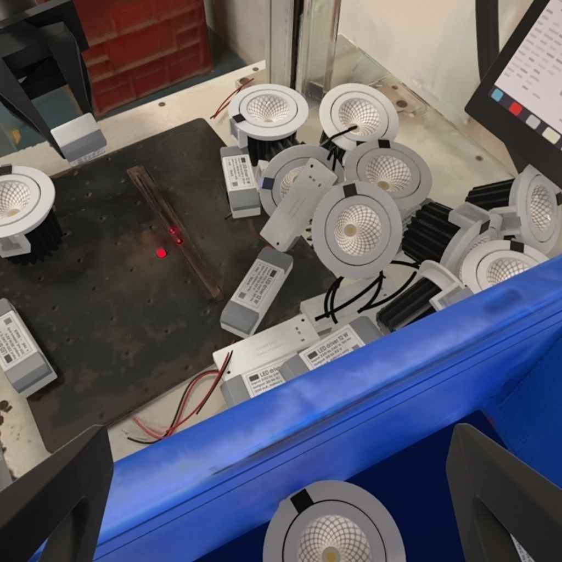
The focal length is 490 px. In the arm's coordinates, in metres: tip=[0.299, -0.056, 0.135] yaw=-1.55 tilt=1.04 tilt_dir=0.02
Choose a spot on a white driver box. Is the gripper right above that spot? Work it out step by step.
White driver box: pixel (73, 140)
Going straight down, the gripper lands at: (275, 541)
Error right in the picture ≈ -0.143 m
Error up in the picture ≈ 0.236 m
Picture right, in the arm's axes = (cos(yaw), sin(yaw)) = (cos(-1.55), sin(-1.55)) = (0.021, -1.000)
Picture up, in the arm's axes = (-sin(yaw), cos(yaw)) = (1.000, 0.021)
Move = error right * picture right + error up * picture up = -0.143 * (0.021, -1.000) + 0.236 * (1.000, 0.021) = (0.233, 0.148) m
Goal = tip + move = (0.299, -0.056) + (0.233, 0.148) = (0.532, 0.092) m
Length of the move = sqrt(0.233^2 + 0.148^2) = 0.276 m
Lined up (within 0.02 m)? 0.276 >= 0.02, so no
